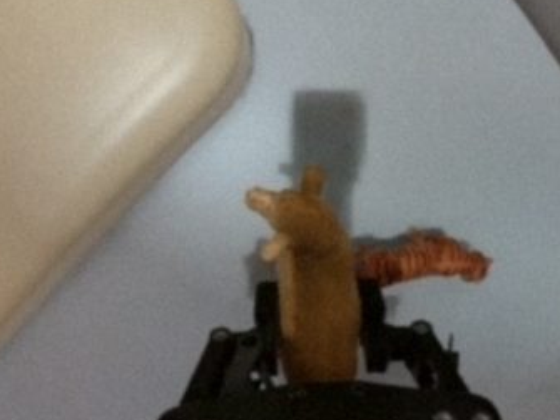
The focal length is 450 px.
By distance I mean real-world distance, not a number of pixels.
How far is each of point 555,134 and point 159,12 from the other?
30.0 centimetres

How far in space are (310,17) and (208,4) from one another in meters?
0.102

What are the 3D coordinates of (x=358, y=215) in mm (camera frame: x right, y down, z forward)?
(53, 4, 304)

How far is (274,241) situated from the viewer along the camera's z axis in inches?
5.00

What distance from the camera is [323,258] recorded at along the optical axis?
13.7 centimetres

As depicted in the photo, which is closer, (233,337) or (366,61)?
(233,337)

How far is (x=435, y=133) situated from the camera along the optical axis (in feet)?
0.984

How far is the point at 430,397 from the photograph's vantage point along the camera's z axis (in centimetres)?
10.9

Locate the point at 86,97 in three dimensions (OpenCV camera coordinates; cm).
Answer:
(-9.4, -5.3, 20.1)

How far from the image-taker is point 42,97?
198 mm

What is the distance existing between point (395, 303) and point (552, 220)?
0.148 meters

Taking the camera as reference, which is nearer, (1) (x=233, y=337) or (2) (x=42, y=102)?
(1) (x=233, y=337)

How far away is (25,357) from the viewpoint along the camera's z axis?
0.985ft

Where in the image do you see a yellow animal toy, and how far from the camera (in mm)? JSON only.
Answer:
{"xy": [310, 333], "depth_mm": 144}

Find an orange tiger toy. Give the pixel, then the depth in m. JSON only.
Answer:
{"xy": [432, 256], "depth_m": 0.261}

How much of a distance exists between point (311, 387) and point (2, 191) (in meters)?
0.183

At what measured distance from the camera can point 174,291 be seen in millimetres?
302

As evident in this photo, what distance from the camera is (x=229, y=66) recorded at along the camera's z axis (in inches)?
8.39

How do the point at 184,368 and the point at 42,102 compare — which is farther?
the point at 184,368
